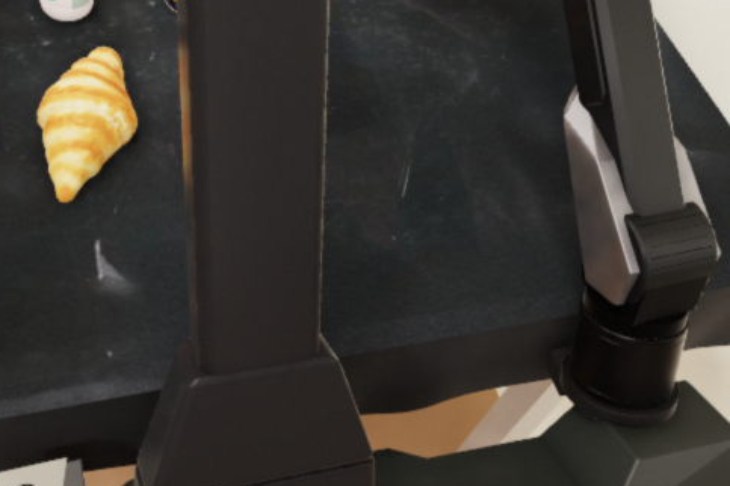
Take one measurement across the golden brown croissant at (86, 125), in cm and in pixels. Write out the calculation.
Real size ≈ 7.6 cm
Edge pixels: (48, 89), (114, 151)
Apparent size = √((114 − 48)² + (151 − 89)²) = 91 px
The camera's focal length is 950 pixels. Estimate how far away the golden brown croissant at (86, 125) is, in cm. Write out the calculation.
Depth = focal length × real size ÷ apparent size = 950 × 7.6 ÷ 91 = 79.3 cm
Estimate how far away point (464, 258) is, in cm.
78.3
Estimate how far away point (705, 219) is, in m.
0.694
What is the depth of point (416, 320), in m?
0.739
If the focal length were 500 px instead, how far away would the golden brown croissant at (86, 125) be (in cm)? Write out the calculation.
Depth = focal length × real size ÷ apparent size = 500 × 7.6 ÷ 91 = 41.8 cm
